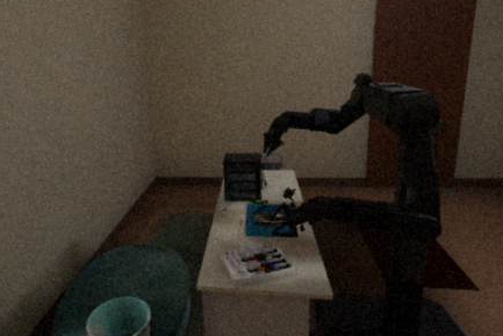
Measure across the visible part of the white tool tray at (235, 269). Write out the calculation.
True size ≈ 23.7 cm
Edges: (226, 269), (285, 256)
Size in pixels = √((285 - 226)² + (269 - 256)²) = 60 px
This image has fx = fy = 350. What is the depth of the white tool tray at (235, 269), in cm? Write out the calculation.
Depth = focal length × true size / size in pixels = 350 × 23.7 / 60 = 138.2 cm
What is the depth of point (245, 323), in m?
1.292
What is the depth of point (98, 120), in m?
2.732
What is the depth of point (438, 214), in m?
1.108
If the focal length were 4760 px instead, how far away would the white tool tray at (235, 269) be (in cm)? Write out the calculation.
Depth = focal length × true size / size in pixels = 4760 × 23.7 / 60 = 1880.2 cm
